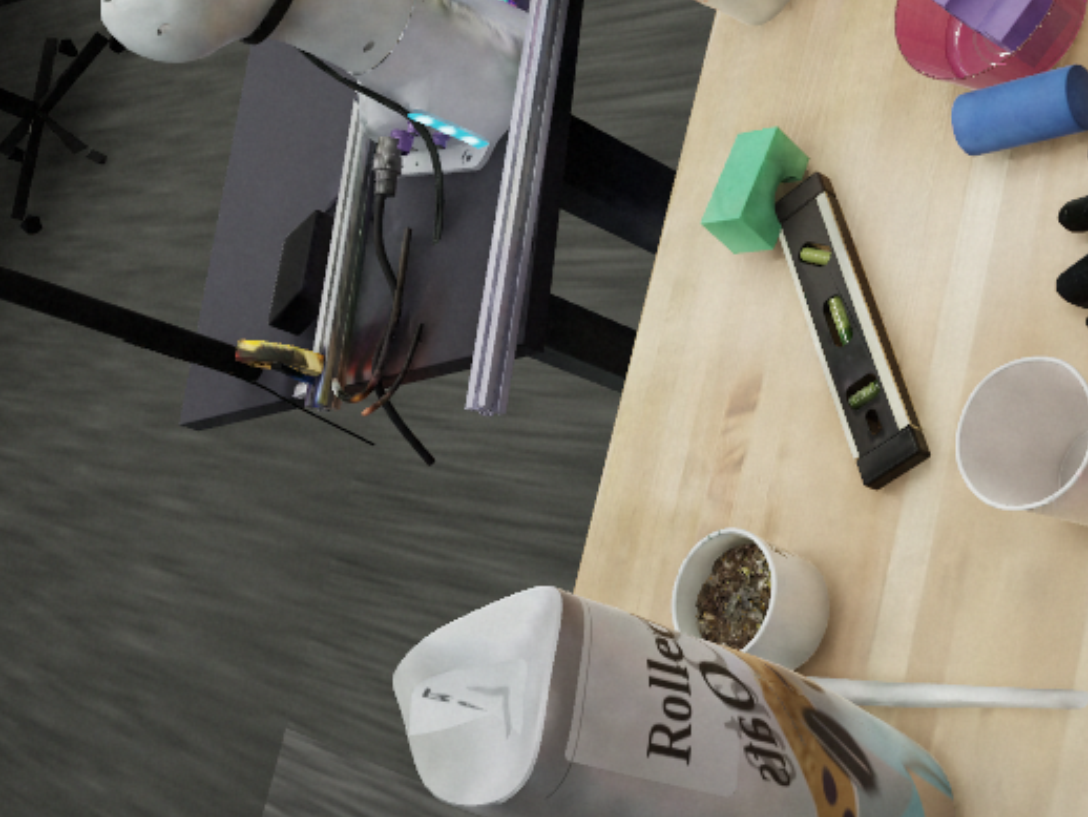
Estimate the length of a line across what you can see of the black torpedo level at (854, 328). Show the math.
Actual span ~ 4.5 cm
Edge pixels: (814, 342), (881, 319)
Span in pixels = sqrt((881 - 814)**2 + (342 - 319)**2) = 71 px
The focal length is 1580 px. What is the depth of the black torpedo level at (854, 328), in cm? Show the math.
Depth = focal length * actual span / span in pixels = 1580 * 4.5 / 71 = 100.1 cm
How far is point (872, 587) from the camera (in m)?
0.928
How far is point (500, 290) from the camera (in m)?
1.357
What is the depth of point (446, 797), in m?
0.725
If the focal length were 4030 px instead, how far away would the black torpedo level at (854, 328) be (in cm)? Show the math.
Depth = focal length * actual span / span in pixels = 4030 * 4.5 / 71 = 255.4 cm
